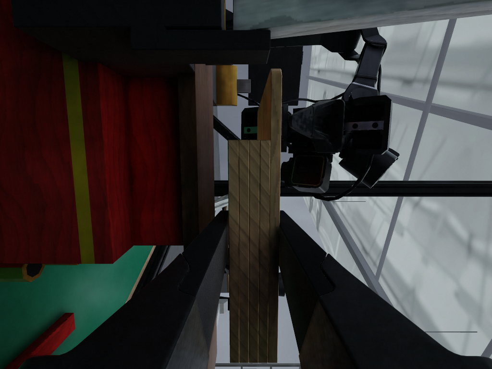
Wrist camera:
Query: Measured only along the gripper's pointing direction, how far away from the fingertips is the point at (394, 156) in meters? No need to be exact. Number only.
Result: 0.22
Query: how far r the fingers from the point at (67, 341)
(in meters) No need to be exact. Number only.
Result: 0.24
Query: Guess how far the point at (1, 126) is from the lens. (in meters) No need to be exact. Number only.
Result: 0.11
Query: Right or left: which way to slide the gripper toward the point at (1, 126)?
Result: left
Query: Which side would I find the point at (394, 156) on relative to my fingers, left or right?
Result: right
